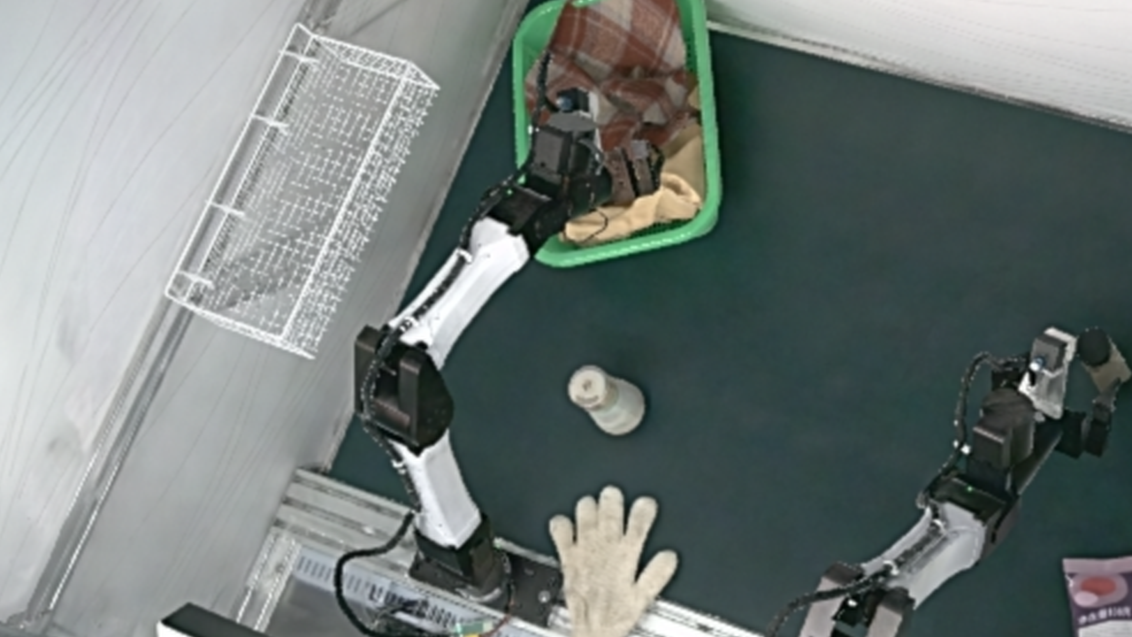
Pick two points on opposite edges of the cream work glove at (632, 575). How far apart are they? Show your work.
Actual size ≈ 13.9 cm
Edges: (563, 583), (673, 571)
Size in the image = √((673 − 563)² + (583 − 571)²) = 111 px
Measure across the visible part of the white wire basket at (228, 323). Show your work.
Actual size ≈ 37.2 cm
Edges: (235, 331), (367, 48)
Size in the image = √((367 − 235)² + (331 − 48)²) = 312 px
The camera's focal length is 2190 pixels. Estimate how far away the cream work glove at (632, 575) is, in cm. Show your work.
Depth = focal length × actual size / size in the image = 2190 × 13.9 / 111 = 274.2 cm
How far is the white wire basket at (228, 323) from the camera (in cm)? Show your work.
Depth = focal length × actual size / size in the image = 2190 × 37.2 / 312 = 261.1 cm
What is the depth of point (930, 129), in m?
2.787
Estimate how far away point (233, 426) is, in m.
2.710
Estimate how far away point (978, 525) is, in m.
2.259
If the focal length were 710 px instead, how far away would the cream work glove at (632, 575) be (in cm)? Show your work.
Depth = focal length × actual size / size in the image = 710 × 13.9 / 111 = 88.9 cm
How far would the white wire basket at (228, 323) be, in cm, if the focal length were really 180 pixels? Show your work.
Depth = focal length × actual size / size in the image = 180 × 37.2 / 312 = 21.5 cm
